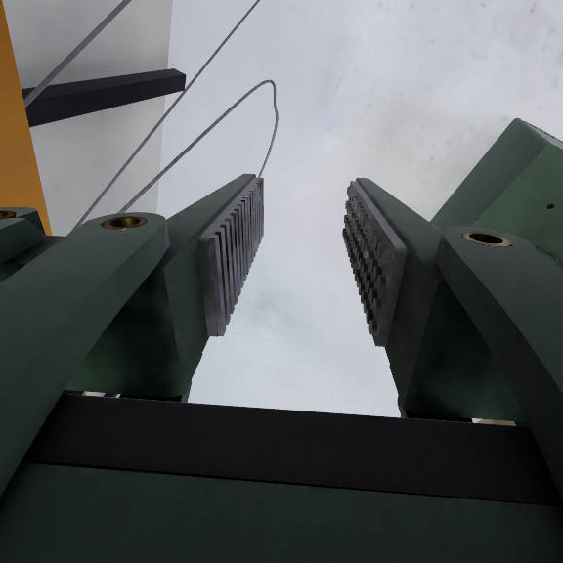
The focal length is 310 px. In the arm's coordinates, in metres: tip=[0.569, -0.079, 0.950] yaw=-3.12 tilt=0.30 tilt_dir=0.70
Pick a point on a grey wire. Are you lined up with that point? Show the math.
Grey wire: at (146, 189)
Going straight down, the gripper lands at: (398, 59)
Error right in the picture ~ -0.311 m
Error up in the picture ~ -0.132 m
Picture right, in the arm's axes = (cos(yaw), sin(yaw)) = (cos(-3.12), sin(-3.12)) = (-1.000, -0.022)
Picture up, in the arm's axes = (-sin(yaw), cos(yaw)) = (0.022, -1.000)
Move = error right * picture right + error up * picture up = -0.311 * (-1.000, -0.022) + (-0.132) * (0.022, -1.000) = (0.308, 0.139) m
Target = tip + move = (0.569, -0.079) + (0.308, 0.139) = (0.877, 0.060) m
Distance to move = sqrt(0.308**2 + 0.139**2) = 0.338 m
Lined up (within 0.02 m)? 0.338 >= 0.02, so no
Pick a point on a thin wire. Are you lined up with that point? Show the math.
Thin wire: at (40, 85)
Going straight down, the gripper lands at: (398, 59)
Error right in the picture ~ -0.261 m
Error up in the picture ~ 0.017 m (measured parallel to the ground, though from here the point appears below the landing spot)
Picture right, in the arm's axes = (cos(yaw), sin(yaw)) = (cos(-3.12), sin(-3.12)) = (-1.000, -0.022)
Picture up, in the arm's axes = (-sin(yaw), cos(yaw)) = (0.022, -1.000)
Move = error right * picture right + error up * picture up = -0.261 * (-1.000, -0.022) + 0.017 * (0.022, -1.000) = (0.261, -0.011) m
Target = tip + move = (0.569, -0.079) + (0.261, -0.011) = (0.830, -0.090) m
Distance to move = sqrt(0.261**2 + (-0.011)**2) = 0.261 m
Lined up (within 0.02 m)? 0.261 >= 0.02, so no
